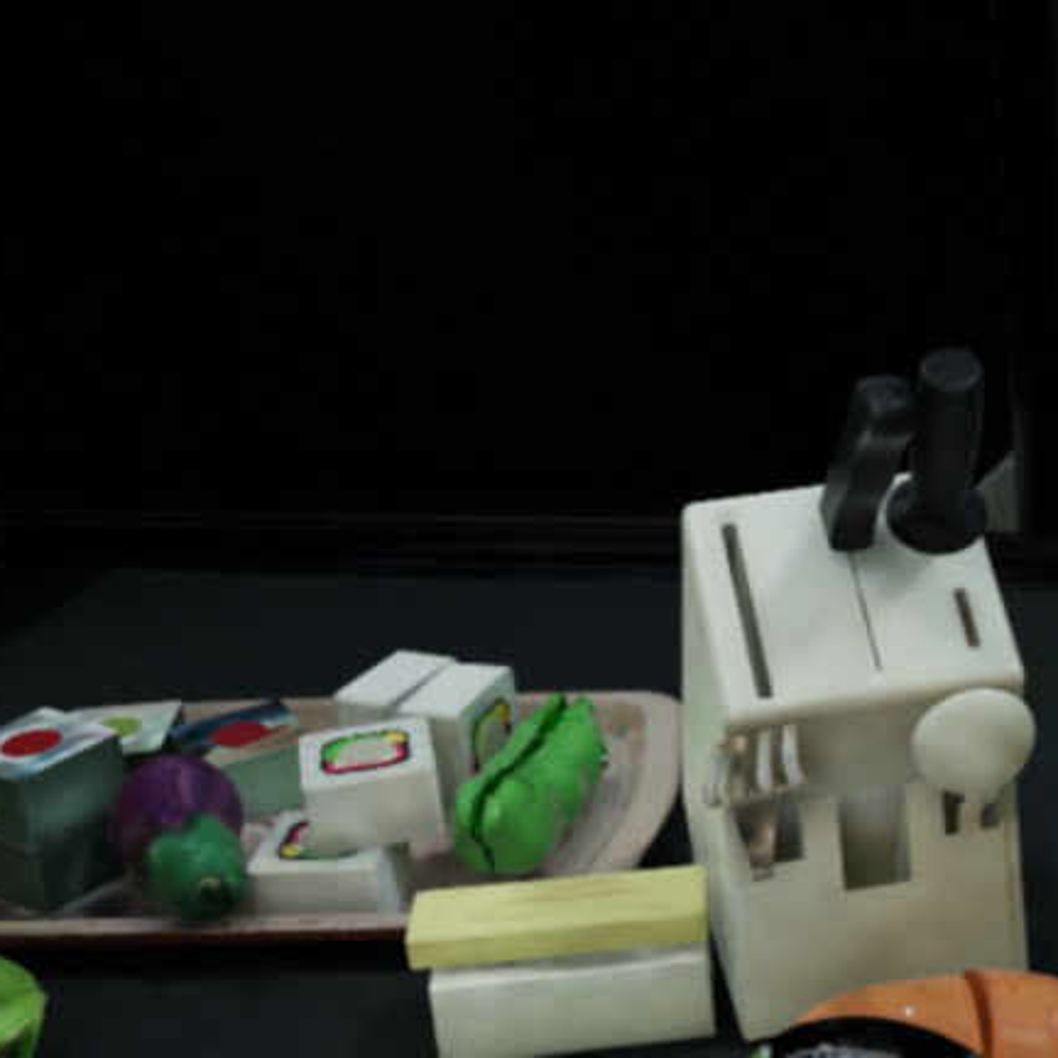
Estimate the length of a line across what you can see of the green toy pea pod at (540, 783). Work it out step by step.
Real span ≈ 2.3 cm
Edge pixels: (517, 762), (577, 815)
Span in pixels = √((577 − 517)² + (815 − 762)²) = 80 px
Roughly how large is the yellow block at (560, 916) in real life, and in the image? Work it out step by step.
Real span ≈ 7.6 cm
Edge pixels: (406, 931), (707, 902)
Span in pixels = √((707 − 406)² + (931 − 902)²) = 302 px
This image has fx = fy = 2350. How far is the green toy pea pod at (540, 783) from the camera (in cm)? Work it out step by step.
Depth = focal length × real span ÷ span in pixels = 2350 × 2.3 ÷ 80 = 67.6 cm
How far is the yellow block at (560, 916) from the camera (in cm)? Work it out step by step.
Depth = focal length × real span ÷ span in pixels = 2350 × 7.6 ÷ 302 = 59.1 cm
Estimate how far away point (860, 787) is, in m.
0.564
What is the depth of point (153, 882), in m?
0.643
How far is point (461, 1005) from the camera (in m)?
0.586
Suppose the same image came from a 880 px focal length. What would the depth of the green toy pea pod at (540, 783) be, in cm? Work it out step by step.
Depth = focal length × real span ÷ span in pixels = 880 × 2.3 ÷ 80 = 25.3 cm
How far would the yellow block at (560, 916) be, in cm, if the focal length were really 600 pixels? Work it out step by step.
Depth = focal length × real span ÷ span in pixels = 600 × 7.6 ÷ 302 = 15.1 cm
